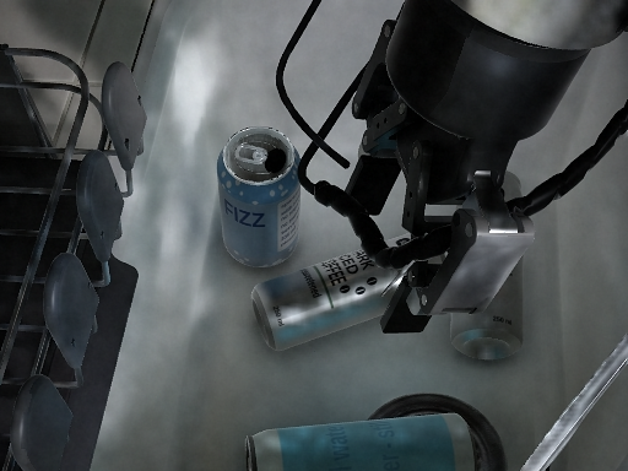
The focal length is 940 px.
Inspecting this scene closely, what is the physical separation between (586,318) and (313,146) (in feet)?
0.912

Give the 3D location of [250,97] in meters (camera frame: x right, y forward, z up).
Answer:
(-0.055, 0.820, 0.120)

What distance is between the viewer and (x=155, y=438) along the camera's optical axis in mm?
667

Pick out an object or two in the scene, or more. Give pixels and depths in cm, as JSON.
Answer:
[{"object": "drink container", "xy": [272, 202], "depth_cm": 71.8}, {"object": "dish rack", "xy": [71, 297], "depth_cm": 43.3}]

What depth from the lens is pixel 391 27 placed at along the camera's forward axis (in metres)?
0.440

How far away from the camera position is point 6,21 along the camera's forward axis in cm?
71.6

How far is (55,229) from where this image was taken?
22.70 inches

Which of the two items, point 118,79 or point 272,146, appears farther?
point 272,146

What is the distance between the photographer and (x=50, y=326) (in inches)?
16.56

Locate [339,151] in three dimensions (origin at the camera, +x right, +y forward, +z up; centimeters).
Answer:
(2.3, 86.2, 7.7)

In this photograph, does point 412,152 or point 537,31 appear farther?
point 412,152

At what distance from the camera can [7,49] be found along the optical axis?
52.3 centimetres

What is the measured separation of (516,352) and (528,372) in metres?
0.019

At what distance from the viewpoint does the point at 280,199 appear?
71.9 centimetres

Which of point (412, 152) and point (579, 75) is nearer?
point (412, 152)

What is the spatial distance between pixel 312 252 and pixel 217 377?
0.460 feet

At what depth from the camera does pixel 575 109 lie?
76.6 centimetres

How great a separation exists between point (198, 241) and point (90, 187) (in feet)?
1.051
